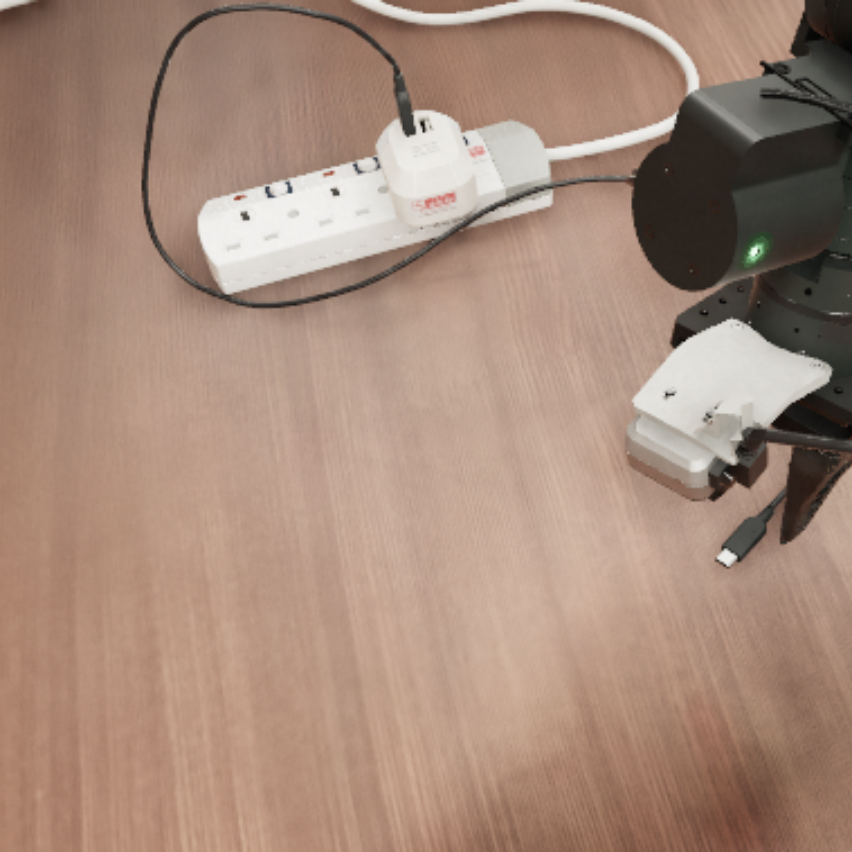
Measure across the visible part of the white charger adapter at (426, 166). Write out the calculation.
Physical size ≈ 5.1 cm
Edge pixels: (384, 180), (469, 154)
Apparent size = √((469 - 384)² + (180 - 154)²) = 89 px
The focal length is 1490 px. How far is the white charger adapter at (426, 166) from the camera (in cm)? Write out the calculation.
Distance from the camera = focal length · physical size / apparent size = 1490 · 5.1 / 89 = 85.4 cm
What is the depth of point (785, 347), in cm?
63.5
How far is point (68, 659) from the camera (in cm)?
72.5
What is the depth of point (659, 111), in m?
0.936
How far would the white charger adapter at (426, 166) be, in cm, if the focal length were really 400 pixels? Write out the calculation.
Distance from the camera = focal length · physical size / apparent size = 400 · 5.1 / 89 = 22.9 cm
